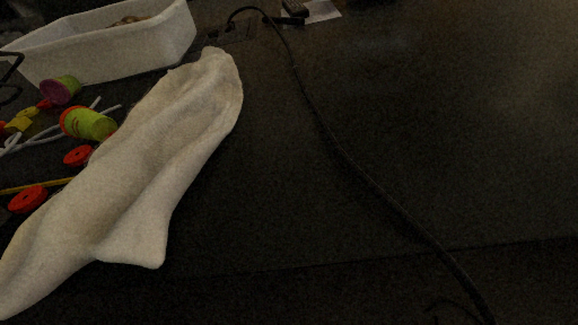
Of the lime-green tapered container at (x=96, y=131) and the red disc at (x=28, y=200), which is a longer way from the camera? the lime-green tapered container
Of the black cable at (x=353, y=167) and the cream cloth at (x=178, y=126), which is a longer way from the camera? the cream cloth
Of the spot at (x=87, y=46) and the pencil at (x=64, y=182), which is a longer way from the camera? the spot at (x=87, y=46)
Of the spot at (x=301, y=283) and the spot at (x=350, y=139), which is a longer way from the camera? the spot at (x=301, y=283)
